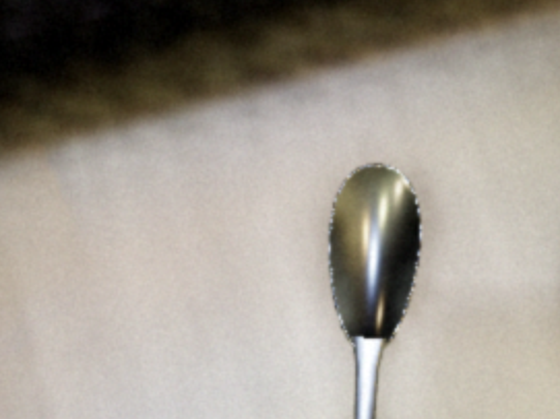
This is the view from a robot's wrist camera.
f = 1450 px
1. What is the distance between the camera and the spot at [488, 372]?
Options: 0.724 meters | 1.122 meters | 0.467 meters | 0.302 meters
0.302 meters
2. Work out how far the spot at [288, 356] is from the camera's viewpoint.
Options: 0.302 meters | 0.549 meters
0.302 meters
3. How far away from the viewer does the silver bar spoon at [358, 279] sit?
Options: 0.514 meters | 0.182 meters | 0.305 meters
0.305 meters
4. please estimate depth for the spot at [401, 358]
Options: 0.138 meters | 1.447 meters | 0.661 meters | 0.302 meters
0.302 meters
